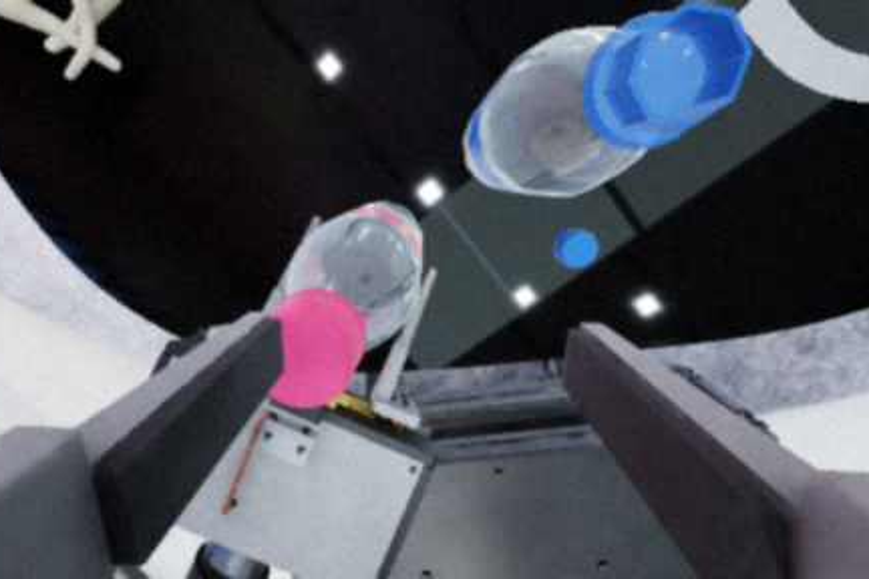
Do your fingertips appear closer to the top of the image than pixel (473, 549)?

Yes.

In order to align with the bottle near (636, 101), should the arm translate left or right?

I'm going with right.

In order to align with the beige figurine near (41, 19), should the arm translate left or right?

I'm going with left.

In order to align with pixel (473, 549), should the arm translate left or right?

I'm going with right.

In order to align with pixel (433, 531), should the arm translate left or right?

I'm going with right.

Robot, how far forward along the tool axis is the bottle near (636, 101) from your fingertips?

Around 2.5cm forward.

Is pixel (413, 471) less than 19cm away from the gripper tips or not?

Yes

